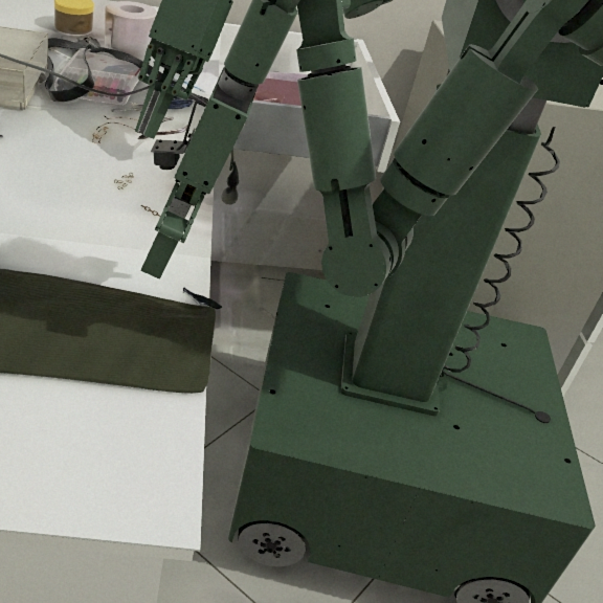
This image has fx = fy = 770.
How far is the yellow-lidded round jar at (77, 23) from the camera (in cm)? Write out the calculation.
Actual size: about 7.9 cm
Endpoints: (54, 20), (92, 25)
Apparent size = sqrt((92 - 54)^2 + (25 - 20)^2) = 38 px
Depth = focal length * actual size / apparent size = 770 * 7.9 / 38 = 160.1 cm
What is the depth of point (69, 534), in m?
0.665
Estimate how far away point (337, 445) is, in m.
1.322
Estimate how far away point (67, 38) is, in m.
1.610
